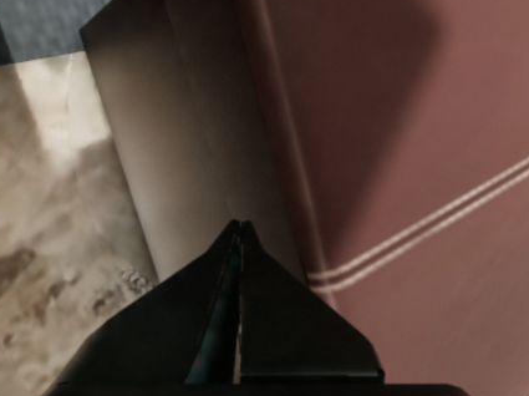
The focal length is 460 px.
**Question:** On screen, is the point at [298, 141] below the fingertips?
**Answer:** no

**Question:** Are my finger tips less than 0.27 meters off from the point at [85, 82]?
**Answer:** no

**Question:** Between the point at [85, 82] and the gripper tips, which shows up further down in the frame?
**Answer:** the gripper tips

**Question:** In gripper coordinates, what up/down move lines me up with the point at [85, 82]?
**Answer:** 0.053 meters up

